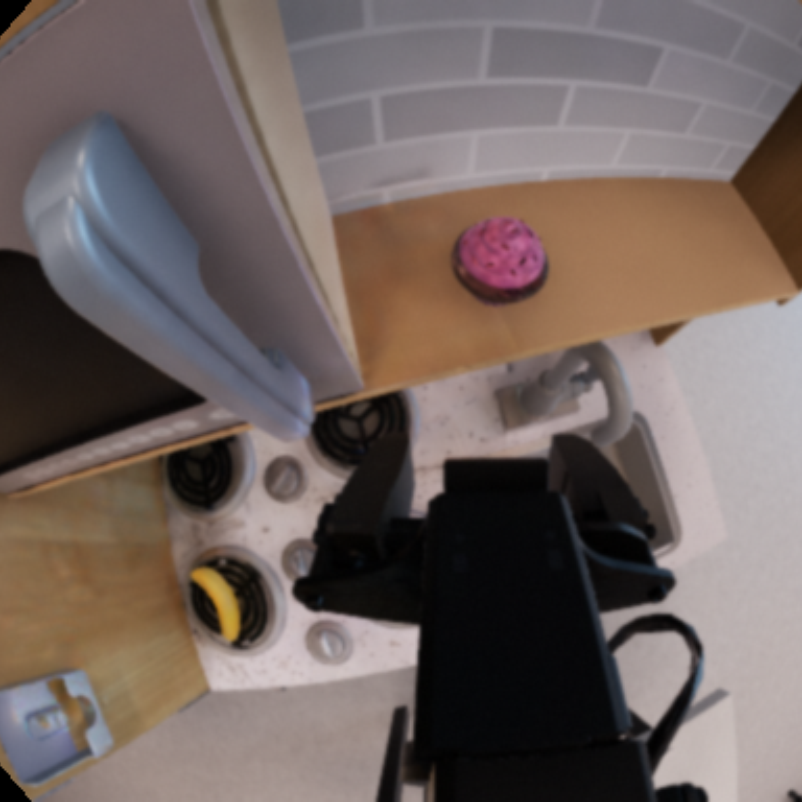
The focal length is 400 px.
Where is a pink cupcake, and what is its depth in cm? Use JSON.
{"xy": [502, 274], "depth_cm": 18.3}
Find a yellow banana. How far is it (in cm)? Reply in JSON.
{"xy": [228, 627], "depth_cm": 33.0}
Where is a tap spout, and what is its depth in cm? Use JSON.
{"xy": [619, 406], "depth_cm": 27.0}
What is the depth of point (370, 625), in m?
0.381
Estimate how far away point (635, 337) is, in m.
0.498
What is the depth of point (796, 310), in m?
1.299
